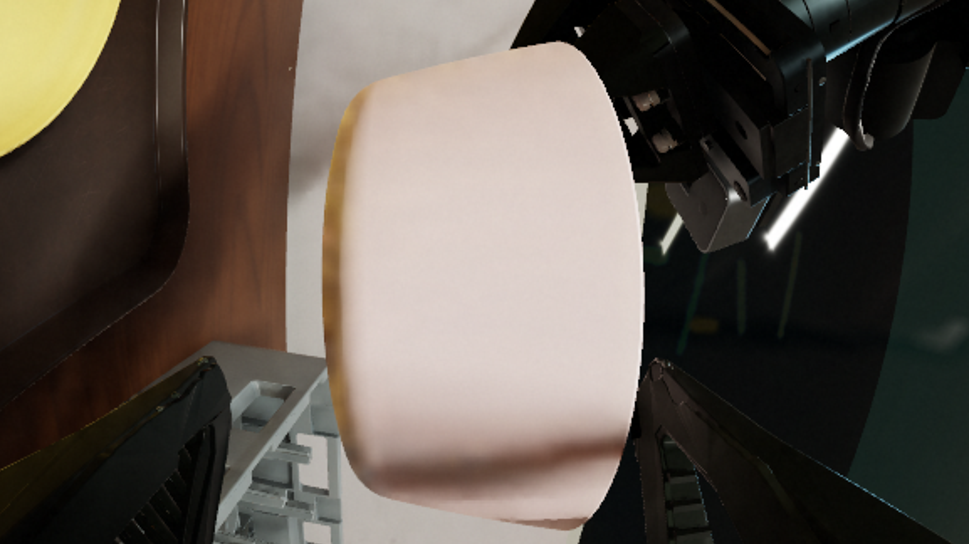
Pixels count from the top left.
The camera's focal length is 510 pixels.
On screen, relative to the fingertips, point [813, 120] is higher.
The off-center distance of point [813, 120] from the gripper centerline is 10 centimetres right.
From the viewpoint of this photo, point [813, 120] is 10 centimetres away.
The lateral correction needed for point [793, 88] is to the right.
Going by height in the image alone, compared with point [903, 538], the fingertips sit higher.
